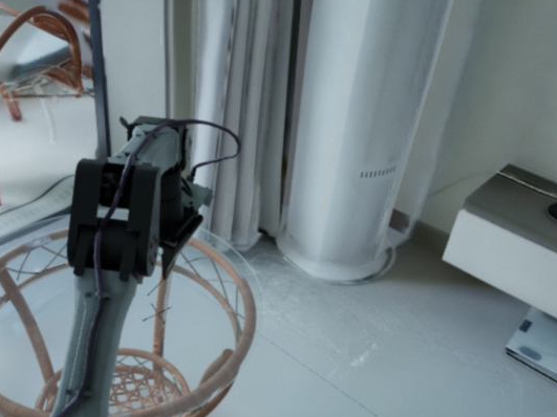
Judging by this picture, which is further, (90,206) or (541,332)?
(541,332)

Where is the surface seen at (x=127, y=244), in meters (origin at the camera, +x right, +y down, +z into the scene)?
(-0.167, 0.040, 0.655)

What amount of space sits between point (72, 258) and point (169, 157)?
22.1cm

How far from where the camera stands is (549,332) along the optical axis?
181.5 cm

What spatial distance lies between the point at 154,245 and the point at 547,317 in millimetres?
1551

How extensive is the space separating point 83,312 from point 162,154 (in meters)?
0.242

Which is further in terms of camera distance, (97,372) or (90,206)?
(90,206)

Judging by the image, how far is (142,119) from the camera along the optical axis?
85.6 centimetres

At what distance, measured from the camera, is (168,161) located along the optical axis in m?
0.822

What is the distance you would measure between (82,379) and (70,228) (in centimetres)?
16.5

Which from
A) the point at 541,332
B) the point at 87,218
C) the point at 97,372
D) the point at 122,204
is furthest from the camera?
the point at 541,332

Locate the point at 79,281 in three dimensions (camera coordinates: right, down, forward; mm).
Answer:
(-218, 79, 642)

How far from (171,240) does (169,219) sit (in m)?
0.034

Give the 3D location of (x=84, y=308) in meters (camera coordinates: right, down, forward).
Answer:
(-0.210, 0.108, 0.634)

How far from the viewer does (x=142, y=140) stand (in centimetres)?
75.2

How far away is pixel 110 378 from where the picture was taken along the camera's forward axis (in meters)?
0.639

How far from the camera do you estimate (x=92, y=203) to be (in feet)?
2.154

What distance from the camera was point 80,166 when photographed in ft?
2.169

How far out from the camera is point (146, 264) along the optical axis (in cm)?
65.8

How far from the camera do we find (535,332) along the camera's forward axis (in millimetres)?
1808

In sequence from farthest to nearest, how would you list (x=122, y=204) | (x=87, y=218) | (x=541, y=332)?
(x=541, y=332), (x=122, y=204), (x=87, y=218)

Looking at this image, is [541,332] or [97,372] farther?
[541,332]

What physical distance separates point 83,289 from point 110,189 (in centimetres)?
11.9
